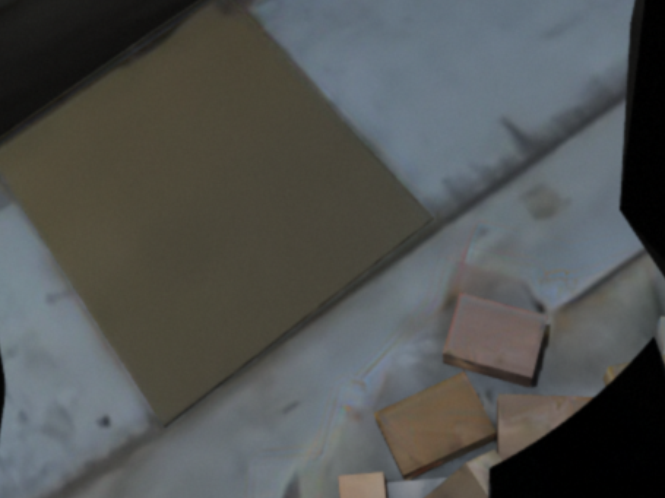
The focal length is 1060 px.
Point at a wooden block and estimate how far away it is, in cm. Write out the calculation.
Position in the image: (434, 421)
Endpoints: (389, 447), (482, 404)
Size in pixels = sqrt((482 - 389)**2 + (447 - 404)**2) = 102 px
Actual size ~ 3.4 cm
Depth = focal length * actual size / size in pixels = 1060 * 3.4 / 102 = 35.3 cm
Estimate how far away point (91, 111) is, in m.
0.433
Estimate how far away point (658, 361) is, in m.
0.017
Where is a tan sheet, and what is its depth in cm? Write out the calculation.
Position in the image: (152, 225)
Endpoints: (76, 291), (322, 100)
Size in pixels = sqrt((322 - 76)**2 + (291 - 100)**2) = 311 px
Actual size ~ 12.1 cm
Depth = focal length * actual size / size in pixels = 1060 * 12.1 / 311 = 41.2 cm
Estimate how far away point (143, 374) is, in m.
0.385
